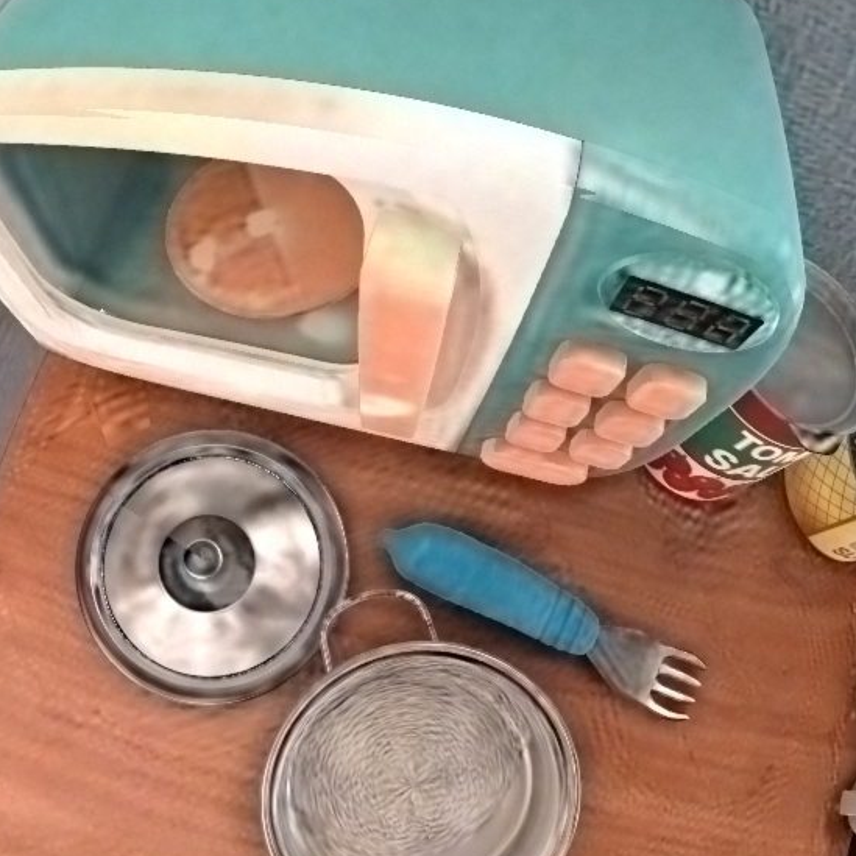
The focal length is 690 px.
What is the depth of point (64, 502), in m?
0.247
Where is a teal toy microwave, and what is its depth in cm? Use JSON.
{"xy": [272, 175], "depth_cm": 13.1}
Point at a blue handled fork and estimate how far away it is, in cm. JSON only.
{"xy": [440, 549], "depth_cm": 22.6}
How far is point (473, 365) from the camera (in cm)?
17.1
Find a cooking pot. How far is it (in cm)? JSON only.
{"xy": [442, 783], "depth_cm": 22.2}
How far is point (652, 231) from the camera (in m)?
0.105
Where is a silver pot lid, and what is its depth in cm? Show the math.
Position in the image: (215, 524)
Edge pixels: (150, 692), (272, 441)
Size in pixels = sqrt((272 - 150)^2 + (692 - 441)^2) = 279 px
Real size: about 9.9 cm
Distance from the camera = focal length * real size / size in pixels = 690 * 9.9 / 279 = 24.5 cm
